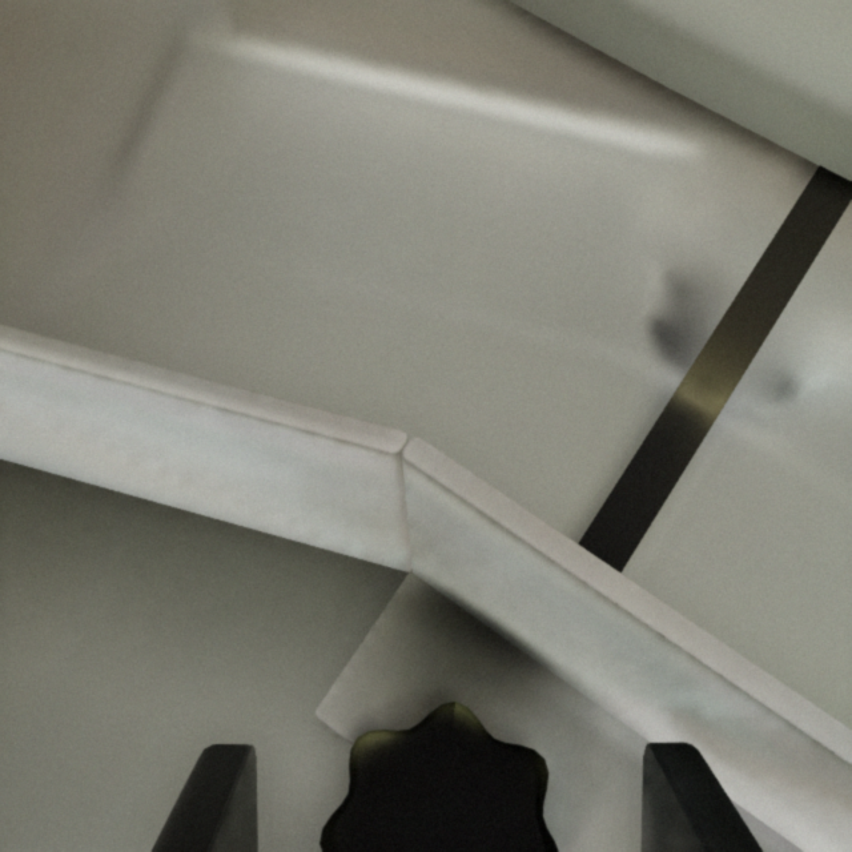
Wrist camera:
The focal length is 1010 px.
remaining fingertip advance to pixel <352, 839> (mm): 7
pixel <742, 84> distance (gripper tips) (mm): 135
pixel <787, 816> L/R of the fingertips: right
